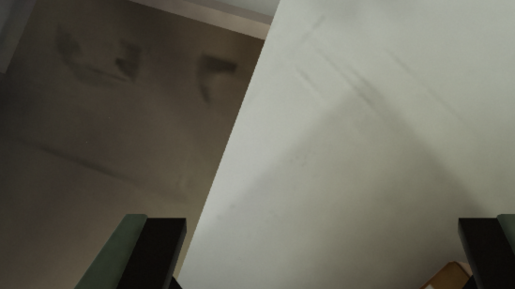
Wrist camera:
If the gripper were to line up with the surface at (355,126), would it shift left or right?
Right.
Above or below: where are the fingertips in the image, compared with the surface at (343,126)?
Below.
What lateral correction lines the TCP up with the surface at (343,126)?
Right: 0.9 cm.
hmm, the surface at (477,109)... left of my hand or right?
Right.
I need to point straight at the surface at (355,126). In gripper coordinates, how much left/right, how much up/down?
Right: 1.3 cm and down: 1.6 cm.
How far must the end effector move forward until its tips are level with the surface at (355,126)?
About 11.3 cm.
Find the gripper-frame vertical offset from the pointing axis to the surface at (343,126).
Down: 1.7 cm.
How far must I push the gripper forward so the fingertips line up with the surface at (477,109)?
About 10.6 cm.
